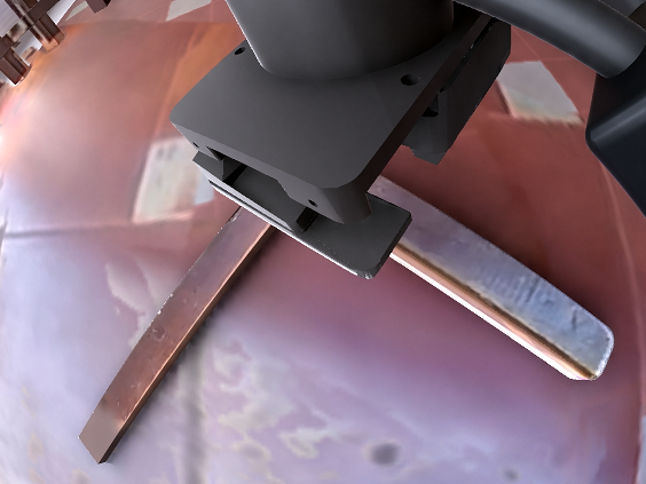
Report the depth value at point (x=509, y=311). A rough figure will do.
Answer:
6 inches
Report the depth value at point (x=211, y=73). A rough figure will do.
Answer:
3 inches
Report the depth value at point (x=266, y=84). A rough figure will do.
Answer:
3 inches
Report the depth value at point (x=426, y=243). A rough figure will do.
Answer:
7 inches
